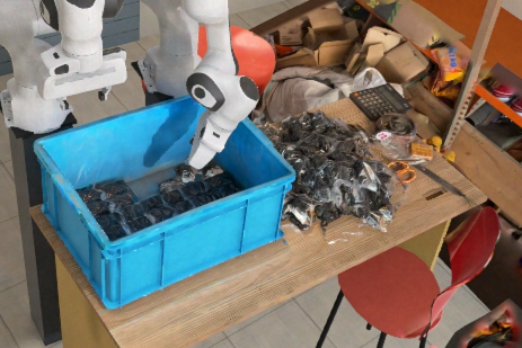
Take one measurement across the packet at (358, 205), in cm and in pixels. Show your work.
Physical size ≈ 8.2 cm
Edge pixels: (342, 201), (369, 208)
Apparent size = √((369 − 342)² + (208 − 201)²) = 28 px
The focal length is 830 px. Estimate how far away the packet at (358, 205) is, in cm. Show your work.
Depth = focal length × physical size ÷ apparent size = 830 × 8.2 ÷ 28 = 243.1 cm
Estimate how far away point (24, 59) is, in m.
2.09
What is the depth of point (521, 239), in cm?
305.8
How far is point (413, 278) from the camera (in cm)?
269.1
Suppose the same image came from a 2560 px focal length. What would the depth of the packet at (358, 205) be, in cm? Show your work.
Depth = focal length × physical size ÷ apparent size = 2560 × 8.2 ÷ 28 = 749.7 cm
